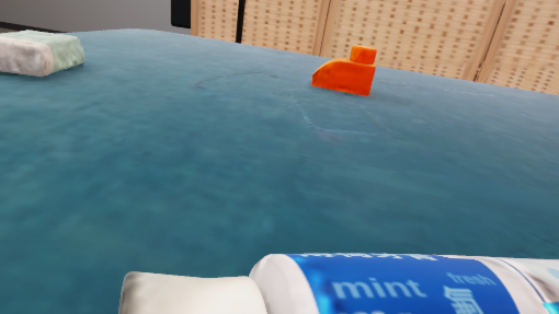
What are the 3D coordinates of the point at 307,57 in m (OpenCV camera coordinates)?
(0.047, -0.169, 0.610)

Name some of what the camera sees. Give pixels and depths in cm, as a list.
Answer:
- orange toy block (357, 71): 38.1 cm

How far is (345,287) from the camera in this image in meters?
0.064

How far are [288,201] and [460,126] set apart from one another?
235 mm

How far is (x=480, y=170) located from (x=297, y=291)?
0.212m

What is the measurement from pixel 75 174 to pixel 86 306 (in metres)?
0.080

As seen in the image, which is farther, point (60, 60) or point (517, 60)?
point (517, 60)

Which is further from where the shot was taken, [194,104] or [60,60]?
[60,60]

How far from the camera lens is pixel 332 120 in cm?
28.6

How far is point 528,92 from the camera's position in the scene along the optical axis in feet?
1.891

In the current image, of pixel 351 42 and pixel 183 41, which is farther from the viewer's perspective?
pixel 351 42

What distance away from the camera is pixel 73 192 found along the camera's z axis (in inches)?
5.61

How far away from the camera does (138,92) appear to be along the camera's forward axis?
0.285 metres

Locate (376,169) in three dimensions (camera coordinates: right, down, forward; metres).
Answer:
(0.057, 0.007, 0.209)

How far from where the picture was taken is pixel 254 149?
21.0cm

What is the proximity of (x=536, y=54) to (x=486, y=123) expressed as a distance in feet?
3.043

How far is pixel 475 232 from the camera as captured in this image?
15.8 cm

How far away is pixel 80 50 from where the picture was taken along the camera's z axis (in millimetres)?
341
